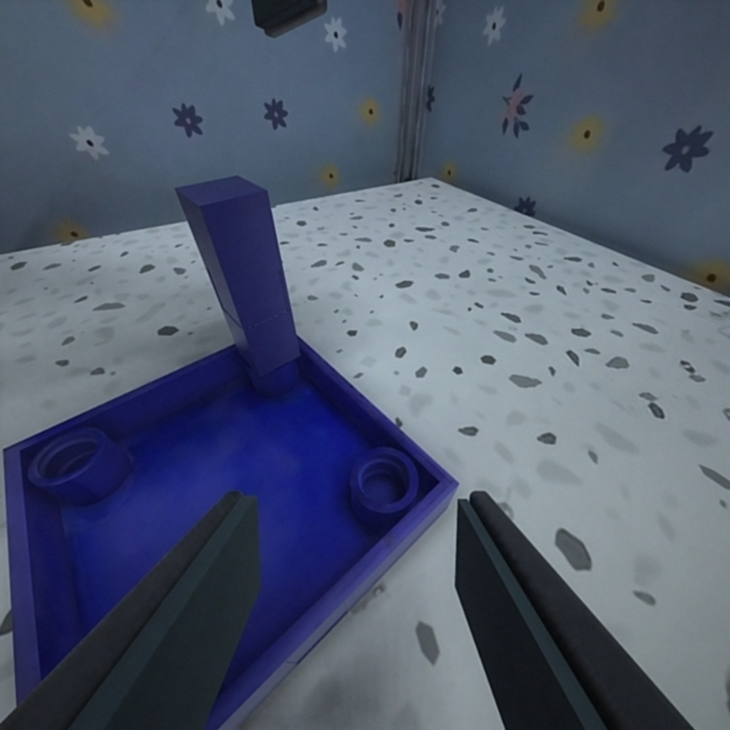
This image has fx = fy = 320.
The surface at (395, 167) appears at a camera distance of 648 mm.
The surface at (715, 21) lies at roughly 281 mm from the camera.
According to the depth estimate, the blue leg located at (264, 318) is 174 mm from the camera.
